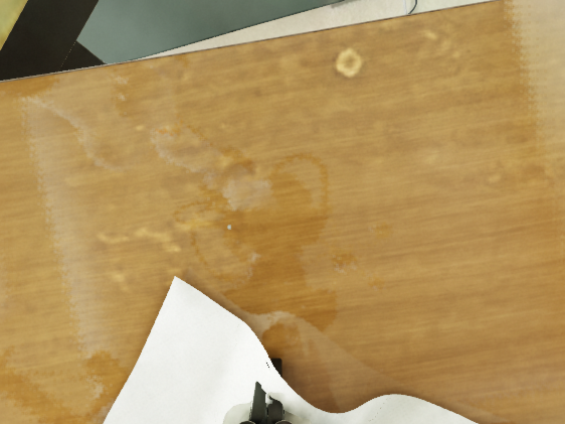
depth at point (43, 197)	12.8 centimetres
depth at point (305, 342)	13.2 centimetres
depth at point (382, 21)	12.6 centimetres
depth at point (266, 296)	13.1 centimetres
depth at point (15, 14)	18.9 centimetres
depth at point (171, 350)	12.9 centimetres
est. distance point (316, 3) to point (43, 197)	120.4 centimetres
